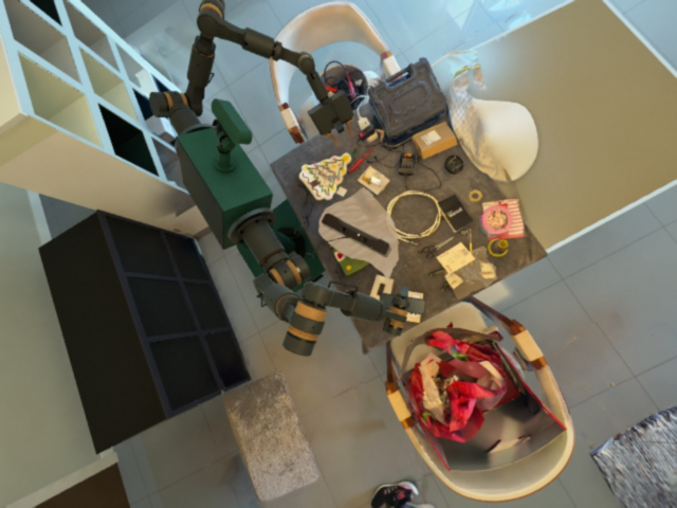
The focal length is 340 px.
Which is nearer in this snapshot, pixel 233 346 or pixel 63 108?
pixel 63 108

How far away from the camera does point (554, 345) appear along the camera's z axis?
6.039ft

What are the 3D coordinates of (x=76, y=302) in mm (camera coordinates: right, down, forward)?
(-1217, 224, 1562)

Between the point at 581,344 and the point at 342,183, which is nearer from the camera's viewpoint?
the point at 342,183

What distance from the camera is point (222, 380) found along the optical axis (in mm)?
1840

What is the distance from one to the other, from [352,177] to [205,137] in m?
0.604

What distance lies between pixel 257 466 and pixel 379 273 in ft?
5.195

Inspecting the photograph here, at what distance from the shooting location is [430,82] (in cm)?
130.2

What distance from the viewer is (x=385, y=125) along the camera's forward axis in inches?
53.06

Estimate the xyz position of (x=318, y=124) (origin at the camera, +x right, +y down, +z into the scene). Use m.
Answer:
(-0.070, -0.461, 1.195)

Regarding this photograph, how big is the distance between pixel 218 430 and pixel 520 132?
2.352 metres

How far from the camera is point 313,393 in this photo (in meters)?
2.081

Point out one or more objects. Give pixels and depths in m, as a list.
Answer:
- small tray box (377, 189): 1.407 m
- crumpled sheet (350, 212): 1.404 m
- white coiled cable (389, 212): 1.369 m

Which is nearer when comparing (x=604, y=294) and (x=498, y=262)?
(x=498, y=262)

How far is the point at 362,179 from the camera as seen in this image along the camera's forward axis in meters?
1.425

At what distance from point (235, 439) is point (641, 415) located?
7.462 feet

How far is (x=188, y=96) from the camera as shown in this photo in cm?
125.0

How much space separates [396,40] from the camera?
2.299m
